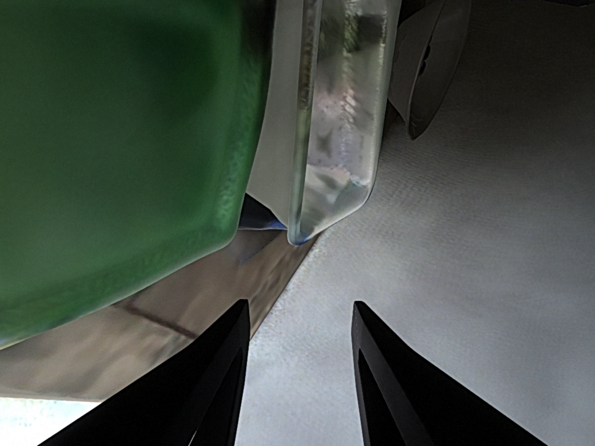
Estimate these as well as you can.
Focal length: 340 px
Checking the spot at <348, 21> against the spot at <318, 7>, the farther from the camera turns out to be the spot at <348, 21>.
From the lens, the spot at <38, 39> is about 88 mm away.
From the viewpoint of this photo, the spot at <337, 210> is 315 mm away.
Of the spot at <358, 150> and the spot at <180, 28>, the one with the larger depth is the spot at <358, 150>.
